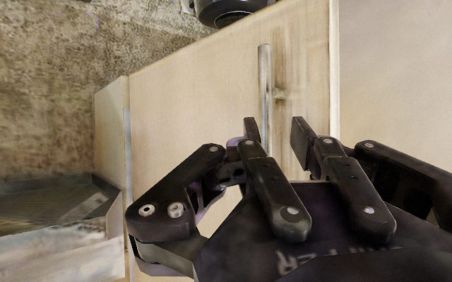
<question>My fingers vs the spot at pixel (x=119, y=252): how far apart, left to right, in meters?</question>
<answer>0.237m left</answer>
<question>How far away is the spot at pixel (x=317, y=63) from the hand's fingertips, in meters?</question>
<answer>0.076m</answer>
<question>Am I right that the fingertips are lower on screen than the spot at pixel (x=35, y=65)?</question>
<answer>yes</answer>
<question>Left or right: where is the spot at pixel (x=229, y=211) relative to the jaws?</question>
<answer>left</answer>
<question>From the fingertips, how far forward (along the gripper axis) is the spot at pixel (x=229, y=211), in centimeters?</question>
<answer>6.1cm</answer>
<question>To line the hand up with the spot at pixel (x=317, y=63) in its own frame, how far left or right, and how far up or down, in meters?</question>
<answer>0.043m right, 0.035m up</answer>
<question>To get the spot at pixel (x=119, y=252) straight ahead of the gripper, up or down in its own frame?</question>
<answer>down</answer>
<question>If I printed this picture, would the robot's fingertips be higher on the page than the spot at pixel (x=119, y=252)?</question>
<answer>yes</answer>
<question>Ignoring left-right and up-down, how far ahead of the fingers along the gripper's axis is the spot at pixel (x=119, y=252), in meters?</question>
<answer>0.168m</answer>
